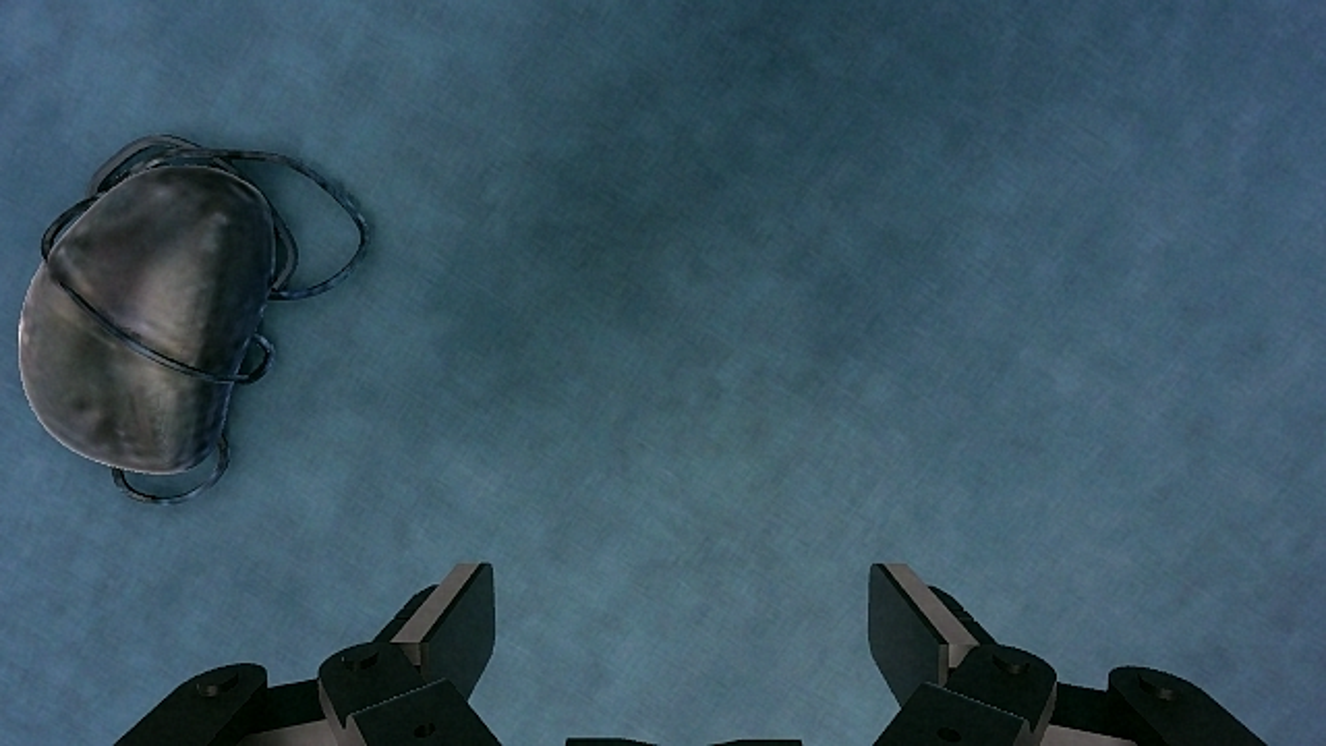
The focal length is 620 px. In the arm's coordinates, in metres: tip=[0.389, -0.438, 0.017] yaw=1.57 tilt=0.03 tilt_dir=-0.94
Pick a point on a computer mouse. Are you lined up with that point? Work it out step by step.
Computer mouse: at (179, 295)
Where the gripper would land: (682, 484)
Error right in the image ≈ -0.161 m
Error up in the image ≈ 0.072 m
Image right, in the arm's axes = (cos(yaw), sin(yaw)) = (cos(1.57), sin(1.57)) = (0.001, 1.000)
Image up, in the arm's axes = (-sin(yaw), cos(yaw)) = (-1.000, 0.001)
Move = error right · image right + error up · image up = -0.161 · (0.001, 1.000) + 0.072 · (-1.000, 0.001) = (-0.072, -0.161) m
Target = tip + move = (0.389, -0.438) + (-0.072, -0.161) = (0.317, -0.599) m
Distance to move = √((-0.072)² + (-0.161)²) = 0.176 m
Lined up (within 0.02 m)? 0.176 ≥ 0.02, so no
